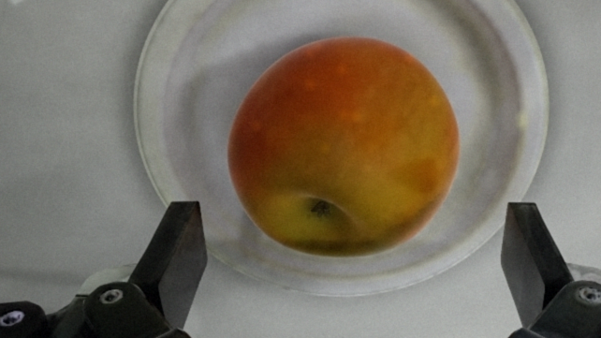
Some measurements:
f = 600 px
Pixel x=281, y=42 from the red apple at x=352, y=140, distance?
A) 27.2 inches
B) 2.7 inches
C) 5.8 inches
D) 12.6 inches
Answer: B)
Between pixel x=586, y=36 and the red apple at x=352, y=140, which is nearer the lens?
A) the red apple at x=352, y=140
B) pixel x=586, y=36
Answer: A)
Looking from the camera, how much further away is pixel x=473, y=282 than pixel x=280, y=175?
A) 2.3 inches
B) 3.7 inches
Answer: B)
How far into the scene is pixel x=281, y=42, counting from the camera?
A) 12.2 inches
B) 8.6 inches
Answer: B)
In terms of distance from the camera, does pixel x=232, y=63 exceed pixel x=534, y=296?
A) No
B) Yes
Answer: B)
